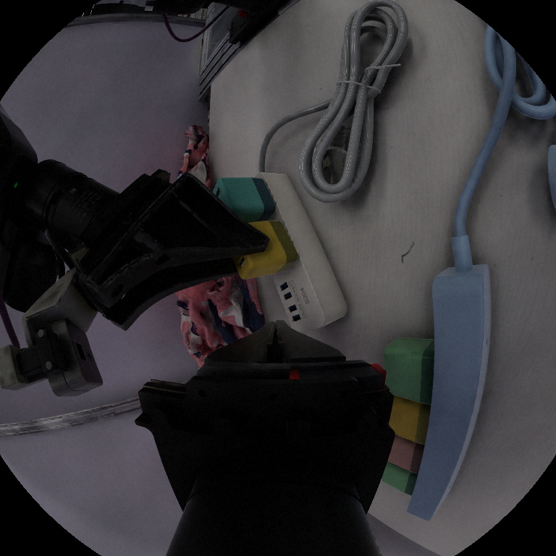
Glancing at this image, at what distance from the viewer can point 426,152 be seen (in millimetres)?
109

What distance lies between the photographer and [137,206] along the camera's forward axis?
136 millimetres

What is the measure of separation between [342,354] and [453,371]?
0.069 m

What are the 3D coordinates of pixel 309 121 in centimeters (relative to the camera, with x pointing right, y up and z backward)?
(3.0, 15.0, -18.0)

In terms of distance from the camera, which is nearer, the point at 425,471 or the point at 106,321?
the point at 425,471

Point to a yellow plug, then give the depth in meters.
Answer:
[273,262], 0.171 meters

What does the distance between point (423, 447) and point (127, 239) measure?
0.242 metres

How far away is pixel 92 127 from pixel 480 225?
0.612 metres

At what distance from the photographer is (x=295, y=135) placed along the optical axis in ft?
0.656

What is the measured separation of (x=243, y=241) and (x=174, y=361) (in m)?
0.498

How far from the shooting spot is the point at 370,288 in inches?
6.79

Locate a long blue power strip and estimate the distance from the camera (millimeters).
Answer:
(447, 411), 86 millimeters

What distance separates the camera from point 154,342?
479 millimetres

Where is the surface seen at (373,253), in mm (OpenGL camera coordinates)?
(73, 19, -164)

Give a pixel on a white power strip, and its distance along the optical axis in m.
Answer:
[308,283], 0.184 m

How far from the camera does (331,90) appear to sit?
0.149 metres

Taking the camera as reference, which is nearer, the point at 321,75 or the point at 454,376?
the point at 454,376

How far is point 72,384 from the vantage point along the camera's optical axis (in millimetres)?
76

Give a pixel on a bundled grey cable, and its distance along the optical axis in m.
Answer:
(340,170), 0.155 m

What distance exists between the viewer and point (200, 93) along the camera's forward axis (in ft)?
1.278
